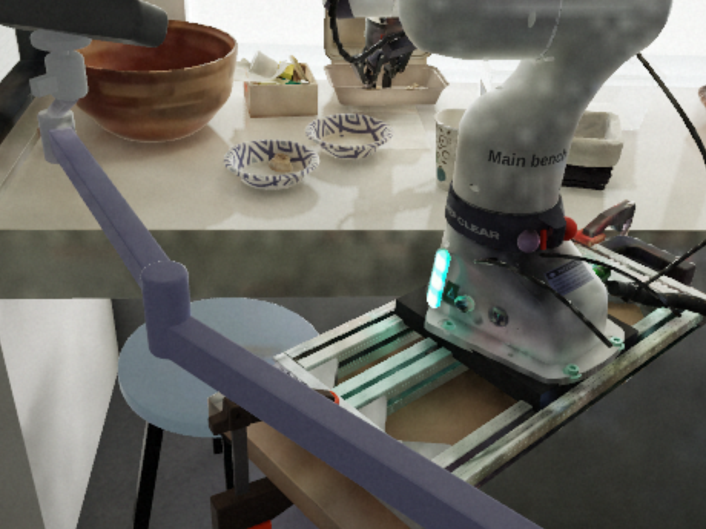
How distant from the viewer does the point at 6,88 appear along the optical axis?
4.834 feet

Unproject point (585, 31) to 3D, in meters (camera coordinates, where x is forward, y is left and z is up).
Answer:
(0.695, -0.204, 0.204)

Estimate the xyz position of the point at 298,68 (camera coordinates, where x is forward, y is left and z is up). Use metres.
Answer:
(1.520, 0.104, 0.374)

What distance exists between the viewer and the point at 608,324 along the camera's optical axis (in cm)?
85.5

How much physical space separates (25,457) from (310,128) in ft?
2.36

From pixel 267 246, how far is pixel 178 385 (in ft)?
1.15

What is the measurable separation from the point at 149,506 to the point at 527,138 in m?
1.15

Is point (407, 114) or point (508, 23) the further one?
point (407, 114)

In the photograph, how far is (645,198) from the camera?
1.27 meters

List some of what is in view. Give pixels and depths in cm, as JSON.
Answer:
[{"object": "patterned paper bowl", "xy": [353, 128], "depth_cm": 142.4}, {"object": "beige box", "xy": [281, 106], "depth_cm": 148.8}]

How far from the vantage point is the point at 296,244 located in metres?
1.15

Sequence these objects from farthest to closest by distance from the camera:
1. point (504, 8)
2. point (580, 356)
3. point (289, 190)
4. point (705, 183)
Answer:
point (705, 183), point (289, 190), point (580, 356), point (504, 8)

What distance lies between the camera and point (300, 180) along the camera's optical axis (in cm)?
124.9

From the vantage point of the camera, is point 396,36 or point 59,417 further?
point 59,417

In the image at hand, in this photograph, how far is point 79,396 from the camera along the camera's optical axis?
5.325ft

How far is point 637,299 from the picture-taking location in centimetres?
90.0

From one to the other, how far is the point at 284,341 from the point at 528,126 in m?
0.83

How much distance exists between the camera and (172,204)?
1.19 m
